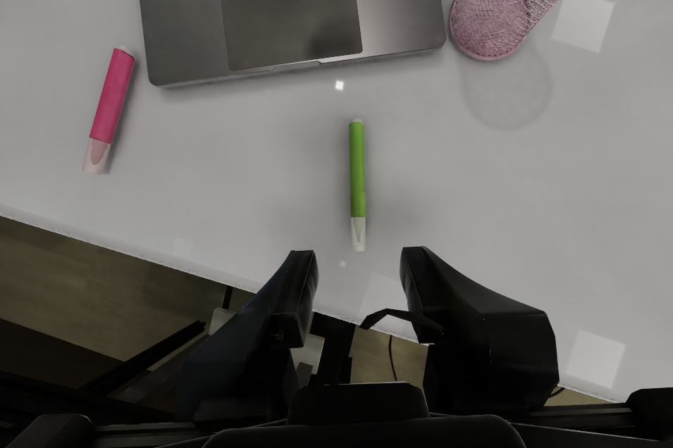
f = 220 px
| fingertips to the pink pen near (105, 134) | left 248 mm, up 58 mm, forward 138 mm |
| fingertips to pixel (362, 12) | right 7 mm, up 164 mm, forward 180 mm |
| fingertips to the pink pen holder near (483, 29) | right 127 mm, up 151 mm, forward 177 mm |
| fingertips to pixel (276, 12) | left 77 mm, up 165 mm, forward 184 mm |
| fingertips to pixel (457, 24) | right 102 mm, up 156 mm, forward 181 mm |
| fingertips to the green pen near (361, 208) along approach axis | 92 mm |
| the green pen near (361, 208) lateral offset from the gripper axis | right 3 mm |
